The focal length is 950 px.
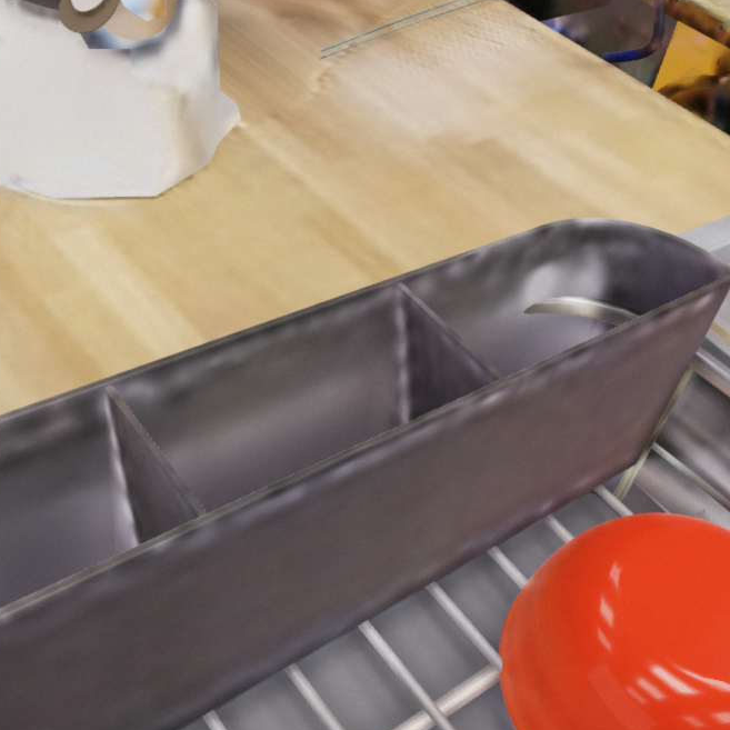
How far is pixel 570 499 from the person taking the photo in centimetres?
36.1

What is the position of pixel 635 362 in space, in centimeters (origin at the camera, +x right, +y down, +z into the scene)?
(8.9, -0.1, 31.4)

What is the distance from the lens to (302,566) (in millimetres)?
259

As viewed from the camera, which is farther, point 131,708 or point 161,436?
point 161,436

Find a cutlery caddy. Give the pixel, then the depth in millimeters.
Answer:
(103,607), 212 millimeters

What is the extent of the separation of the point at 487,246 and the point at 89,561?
16.0 centimetres

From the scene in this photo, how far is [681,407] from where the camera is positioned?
362 millimetres

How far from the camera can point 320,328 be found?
285 mm

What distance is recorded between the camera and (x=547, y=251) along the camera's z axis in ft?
1.105

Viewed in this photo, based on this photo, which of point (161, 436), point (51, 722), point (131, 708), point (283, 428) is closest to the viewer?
point (51, 722)

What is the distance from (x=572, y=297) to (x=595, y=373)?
0.215 ft

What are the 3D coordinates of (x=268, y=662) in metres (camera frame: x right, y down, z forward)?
(-0.029, 0.090, 0.285)

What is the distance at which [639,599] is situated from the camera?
0.288 metres

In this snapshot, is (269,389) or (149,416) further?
(269,389)

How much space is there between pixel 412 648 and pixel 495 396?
0.389ft

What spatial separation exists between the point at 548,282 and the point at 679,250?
0.154 feet

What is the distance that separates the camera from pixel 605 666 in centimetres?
27.8

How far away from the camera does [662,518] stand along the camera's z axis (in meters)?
0.318
